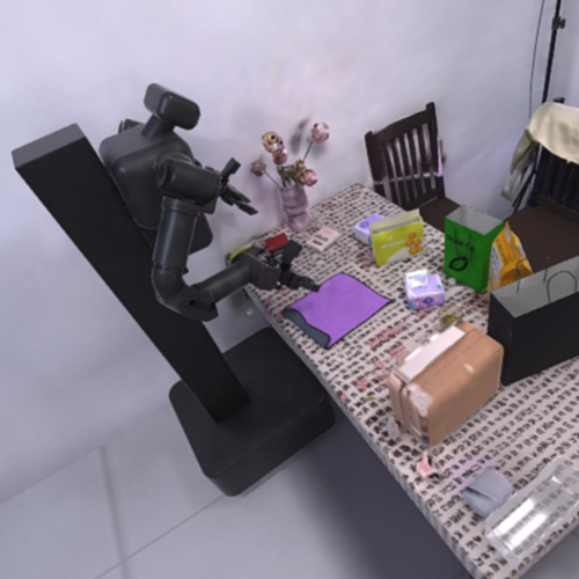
Operator: The clear storage box at (552, 503) and the dried pink flowers at (295, 174): which is further from the camera? Format: JSON
Robot: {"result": "dried pink flowers"}
Operator: What's the as-the-crow-flies distance from point (381, 448) to the yellow green snack box at (397, 244) (cm)? Format: JSON
Robot: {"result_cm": 79}
Operator: i need the depth for the black paper bag at (571, 290)
[cm] Format: JSON
Robot: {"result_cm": 118}
Operator: Which is the closer of the two, the yellow green snack box at (397, 244) or point (576, 441)? Format: JSON
Robot: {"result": "point (576, 441)"}
